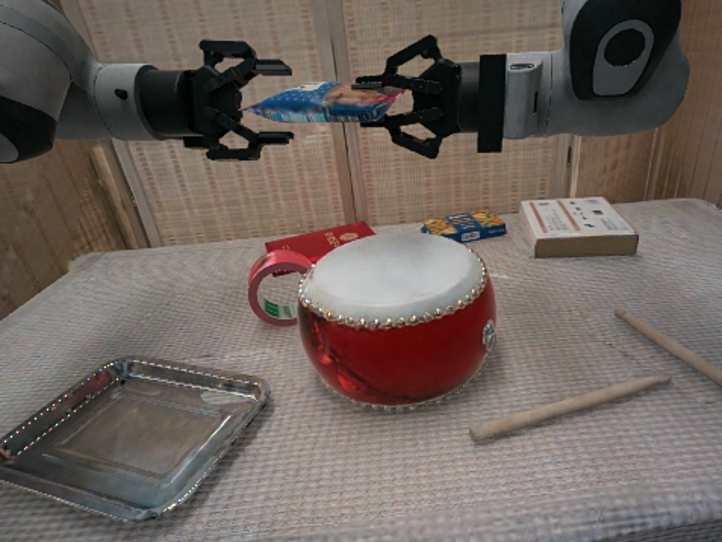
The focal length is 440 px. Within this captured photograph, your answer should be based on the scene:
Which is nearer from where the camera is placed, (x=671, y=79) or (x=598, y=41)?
(x=598, y=41)

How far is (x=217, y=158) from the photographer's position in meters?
0.562

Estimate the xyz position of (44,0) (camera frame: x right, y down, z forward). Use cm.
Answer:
(-32.1, -27.7, 49.4)

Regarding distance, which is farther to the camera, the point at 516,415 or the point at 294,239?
the point at 294,239

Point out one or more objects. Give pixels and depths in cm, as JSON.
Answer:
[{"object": "red drum", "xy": [379, 332], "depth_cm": 43.1}, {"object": "red tape roll", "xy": [268, 314], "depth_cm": 66.0}, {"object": "silver metal tray", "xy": [135, 441], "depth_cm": 49.9}]

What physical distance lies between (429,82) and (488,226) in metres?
0.432

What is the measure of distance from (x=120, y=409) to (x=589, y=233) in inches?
29.21

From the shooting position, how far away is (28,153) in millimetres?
484

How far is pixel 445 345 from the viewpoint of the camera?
0.436 meters

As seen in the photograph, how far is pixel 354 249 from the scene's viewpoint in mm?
566

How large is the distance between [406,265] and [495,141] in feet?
0.546

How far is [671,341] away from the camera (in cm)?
49.0

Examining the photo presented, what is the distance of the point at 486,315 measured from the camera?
18.39 inches

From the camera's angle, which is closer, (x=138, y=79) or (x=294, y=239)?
(x=138, y=79)

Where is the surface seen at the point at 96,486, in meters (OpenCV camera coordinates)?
(-0.255, 0.211, 0.451)

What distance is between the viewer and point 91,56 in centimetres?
55.7

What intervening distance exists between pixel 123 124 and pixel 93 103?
0.115 ft

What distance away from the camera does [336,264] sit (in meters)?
0.533
